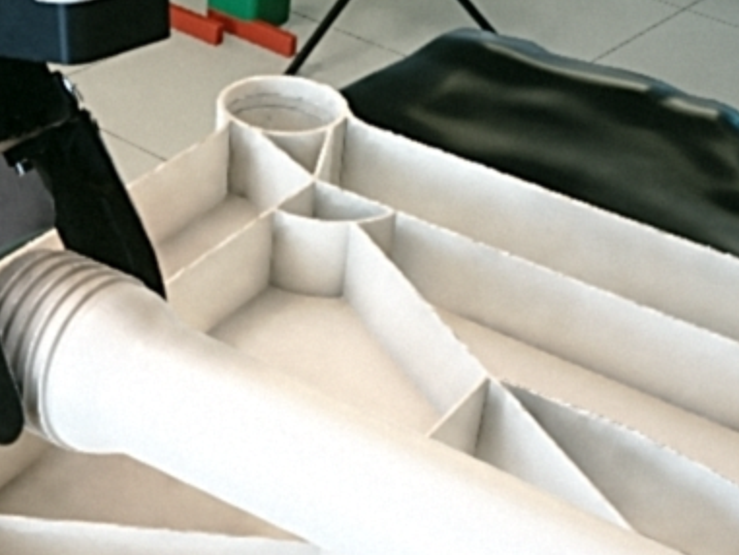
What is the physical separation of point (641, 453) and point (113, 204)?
0.192 m

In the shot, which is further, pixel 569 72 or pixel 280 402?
pixel 569 72

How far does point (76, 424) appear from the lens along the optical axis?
1.291 ft

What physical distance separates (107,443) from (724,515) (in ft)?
0.671

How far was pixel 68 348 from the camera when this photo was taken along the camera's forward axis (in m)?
0.389

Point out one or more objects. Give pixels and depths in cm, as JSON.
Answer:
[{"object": "white table leg", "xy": [546, 554], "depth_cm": 33.6}]

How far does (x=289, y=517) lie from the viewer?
36.7 centimetres

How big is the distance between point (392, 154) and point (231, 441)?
0.297 metres

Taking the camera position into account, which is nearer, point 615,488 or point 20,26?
point 20,26

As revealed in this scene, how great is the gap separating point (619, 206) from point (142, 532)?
0.345 meters

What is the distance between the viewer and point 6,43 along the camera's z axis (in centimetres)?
36.5

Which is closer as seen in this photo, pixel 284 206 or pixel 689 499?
pixel 689 499

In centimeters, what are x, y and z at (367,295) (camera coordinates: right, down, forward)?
(-0.1, 0.7, 57.7)

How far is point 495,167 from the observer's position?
0.712m

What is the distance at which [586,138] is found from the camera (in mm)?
747

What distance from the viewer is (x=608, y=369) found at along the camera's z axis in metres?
0.568

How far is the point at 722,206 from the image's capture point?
702 millimetres

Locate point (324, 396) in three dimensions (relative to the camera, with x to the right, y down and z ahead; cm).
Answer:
(-1.2, 3.1, 37.6)
